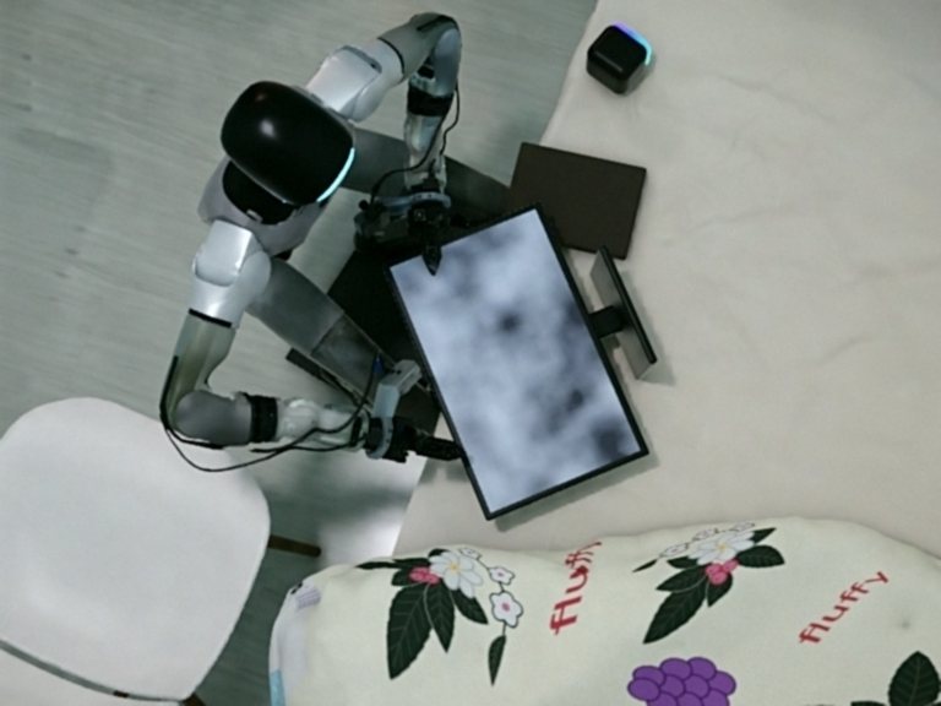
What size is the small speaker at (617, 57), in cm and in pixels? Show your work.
Real span ≈ 9.3 cm
Edges: (599, 82), (635, 33)
Span in pixels = √((635 − 599)² + (82 − 33)²) = 61 px
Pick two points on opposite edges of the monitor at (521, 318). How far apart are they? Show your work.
Real span ≈ 39.8 cm
Edges: (483, 224), (588, 480)
Span in pixels = √((588 − 483)² + (480 − 224)²) = 277 px
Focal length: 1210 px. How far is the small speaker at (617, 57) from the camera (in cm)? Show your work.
Depth = focal length × real span / span in pixels = 1210 × 9.3 / 61 = 184.5 cm
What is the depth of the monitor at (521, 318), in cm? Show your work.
Depth = focal length × real span / span in pixels = 1210 × 39.8 / 277 = 173.9 cm
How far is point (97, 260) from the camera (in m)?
2.372
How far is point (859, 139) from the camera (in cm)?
186.8
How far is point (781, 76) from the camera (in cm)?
189.7
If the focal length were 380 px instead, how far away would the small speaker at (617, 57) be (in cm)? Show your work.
Depth = focal length × real span / span in pixels = 380 × 9.3 / 61 = 57.9 cm
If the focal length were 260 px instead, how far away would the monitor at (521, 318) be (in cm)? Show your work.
Depth = focal length × real span / span in pixels = 260 × 39.8 / 277 = 37.4 cm
